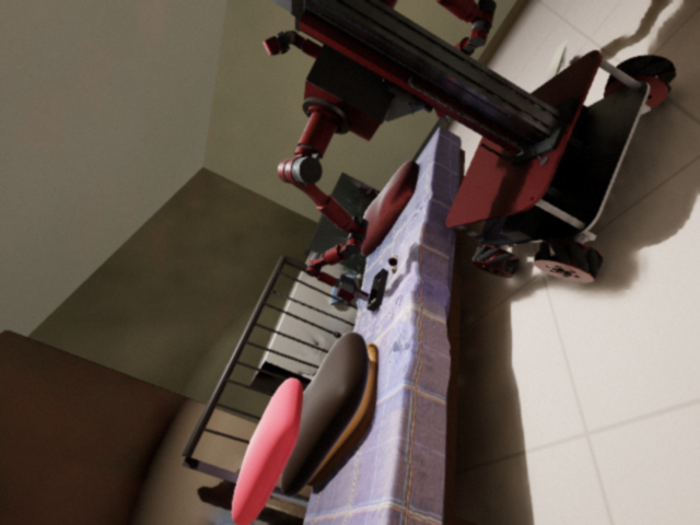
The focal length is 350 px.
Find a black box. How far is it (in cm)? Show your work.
Position in the image: (384, 275)
Edge pixels: (372, 311), (383, 268)
Apparent size = √((383 - 372)² + (311 - 268)²) = 44 px
Physical size ≈ 22.2 cm
Depth = focal length · physical size / apparent size = 350 · 22.2 / 44 = 176.6 cm
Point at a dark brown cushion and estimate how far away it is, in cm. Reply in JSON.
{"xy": [325, 408], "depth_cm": 110.7}
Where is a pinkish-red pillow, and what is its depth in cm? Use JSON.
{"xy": [275, 443], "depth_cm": 107.4}
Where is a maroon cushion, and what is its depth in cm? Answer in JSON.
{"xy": [395, 189], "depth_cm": 188.1}
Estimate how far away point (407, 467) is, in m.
0.91
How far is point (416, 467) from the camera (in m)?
0.92
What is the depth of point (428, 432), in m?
0.99
